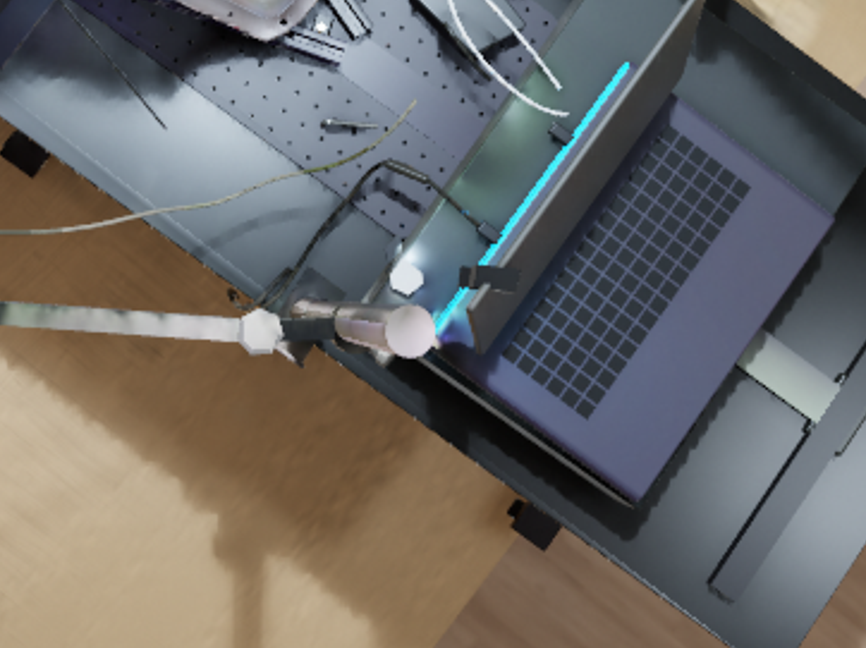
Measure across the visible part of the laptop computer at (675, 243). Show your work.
Actual span ≈ 27.8 cm
Edge pixels: (557, 157), (769, 312)
Span in pixels = √((769 − 557)² + (312 − 157)²) = 263 px
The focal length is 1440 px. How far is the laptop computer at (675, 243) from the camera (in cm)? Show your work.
Depth = focal length × actual span ÷ span in pixels = 1440 × 27.8 ÷ 263 = 152.2 cm
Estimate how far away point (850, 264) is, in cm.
163.7
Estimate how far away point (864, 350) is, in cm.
161.8
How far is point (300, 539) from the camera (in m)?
2.327
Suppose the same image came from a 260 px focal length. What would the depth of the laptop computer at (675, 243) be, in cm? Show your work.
Depth = focal length × actual span ÷ span in pixels = 260 × 27.8 ÷ 263 = 27.5 cm
